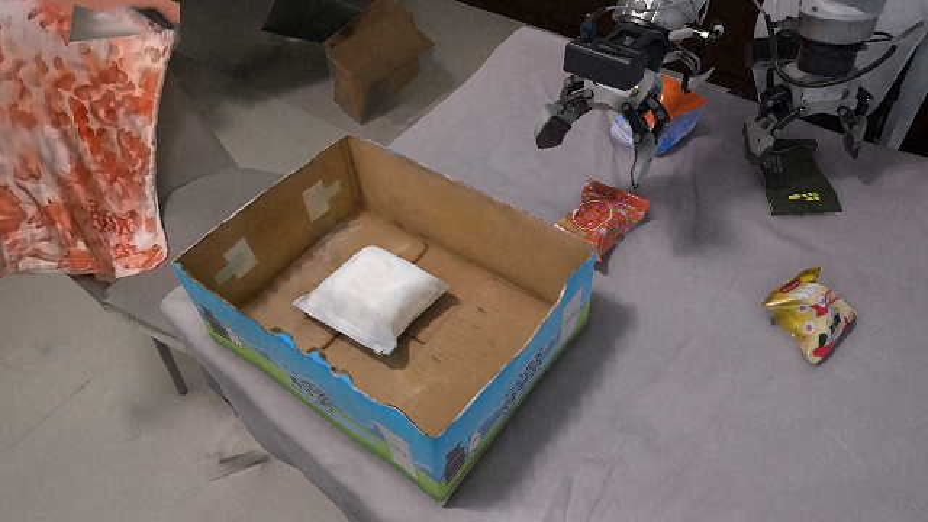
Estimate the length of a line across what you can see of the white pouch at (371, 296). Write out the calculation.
True size ≈ 10.4 cm
Endpoints: (348, 336), (395, 255)
Apparent size = √((395 - 348)² + (336 - 255)²) = 94 px
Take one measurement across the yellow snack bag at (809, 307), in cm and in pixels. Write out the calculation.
True size ≈ 7.5 cm
Endpoints: (786, 281), (837, 339)
Apparent size = √((837 - 786)² + (339 - 281)²) = 77 px
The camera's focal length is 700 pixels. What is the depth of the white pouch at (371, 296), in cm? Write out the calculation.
Distance = focal length × true size / apparent size = 700 × 10.4 / 94 = 77.4 cm
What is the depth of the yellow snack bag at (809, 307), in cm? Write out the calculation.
Distance = focal length × true size / apparent size = 700 × 7.5 / 77 = 68.2 cm
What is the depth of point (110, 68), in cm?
125.0
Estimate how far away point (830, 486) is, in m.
0.62
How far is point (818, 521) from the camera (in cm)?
60.3
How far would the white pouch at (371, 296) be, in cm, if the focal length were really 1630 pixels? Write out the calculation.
Distance = focal length × true size / apparent size = 1630 × 10.4 / 94 = 180.3 cm
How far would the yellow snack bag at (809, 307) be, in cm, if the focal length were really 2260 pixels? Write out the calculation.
Distance = focal length × true size / apparent size = 2260 × 7.5 / 77 = 220.1 cm
